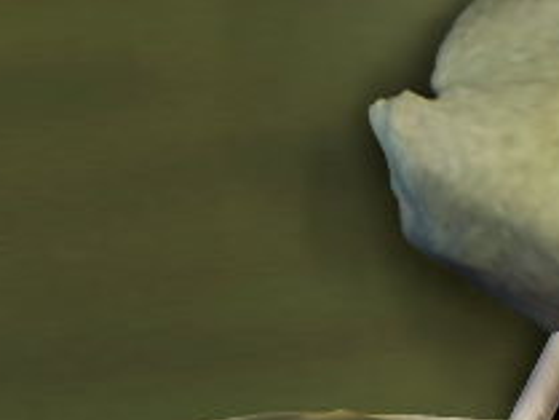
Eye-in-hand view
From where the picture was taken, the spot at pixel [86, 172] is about 0.379 meters away.
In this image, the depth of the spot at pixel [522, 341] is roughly 0.355 meters.
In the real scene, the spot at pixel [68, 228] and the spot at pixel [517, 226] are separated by 0.109 meters, point to point.
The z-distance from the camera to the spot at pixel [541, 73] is 0.340 meters.
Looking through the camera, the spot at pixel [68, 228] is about 0.375 meters away.
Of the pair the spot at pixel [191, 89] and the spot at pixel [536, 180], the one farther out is the spot at pixel [191, 89].
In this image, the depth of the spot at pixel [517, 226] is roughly 0.324 meters.
